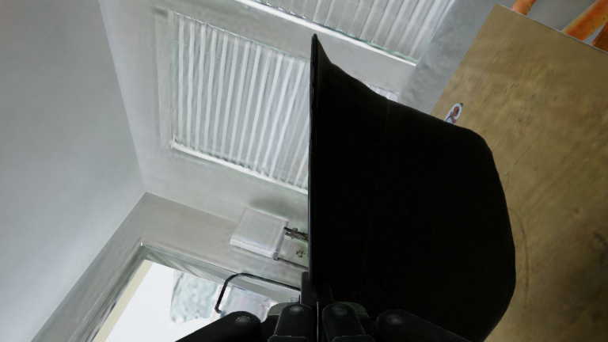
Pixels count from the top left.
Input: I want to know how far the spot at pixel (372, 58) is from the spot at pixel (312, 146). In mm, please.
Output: 1483
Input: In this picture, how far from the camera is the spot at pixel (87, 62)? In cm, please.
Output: 163
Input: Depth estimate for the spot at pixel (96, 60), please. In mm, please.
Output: 1693
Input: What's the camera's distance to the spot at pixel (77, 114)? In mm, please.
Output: 1658
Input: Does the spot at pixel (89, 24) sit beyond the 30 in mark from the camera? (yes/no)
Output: yes
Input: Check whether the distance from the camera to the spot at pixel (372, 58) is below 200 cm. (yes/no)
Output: yes
